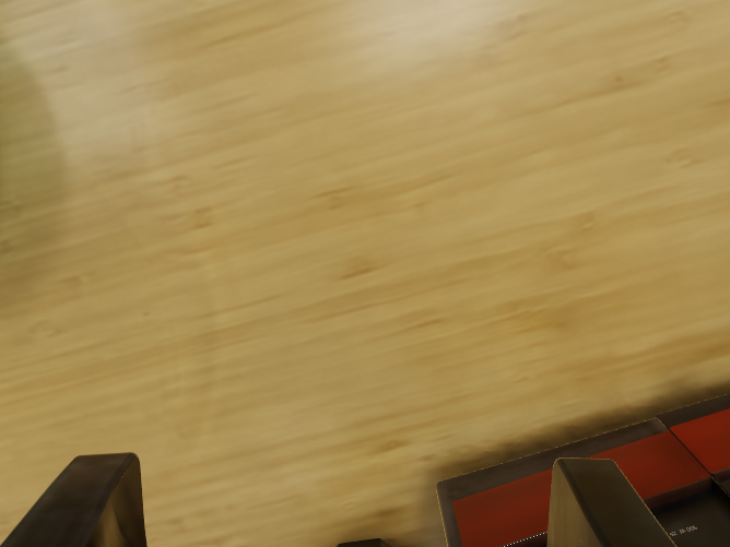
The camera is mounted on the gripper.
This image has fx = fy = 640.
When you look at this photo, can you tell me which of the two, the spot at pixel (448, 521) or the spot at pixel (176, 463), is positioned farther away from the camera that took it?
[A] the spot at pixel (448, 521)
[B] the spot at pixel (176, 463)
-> B
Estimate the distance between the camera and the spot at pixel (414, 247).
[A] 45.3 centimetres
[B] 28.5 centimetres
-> B
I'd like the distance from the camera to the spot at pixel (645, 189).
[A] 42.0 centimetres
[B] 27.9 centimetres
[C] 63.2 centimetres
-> B
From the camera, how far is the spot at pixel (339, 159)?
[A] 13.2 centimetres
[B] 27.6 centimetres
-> B
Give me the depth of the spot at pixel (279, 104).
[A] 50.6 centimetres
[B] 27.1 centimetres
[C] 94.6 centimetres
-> B
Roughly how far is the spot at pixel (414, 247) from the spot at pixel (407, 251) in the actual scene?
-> 0.4 centimetres.
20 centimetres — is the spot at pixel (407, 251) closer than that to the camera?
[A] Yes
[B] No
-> B
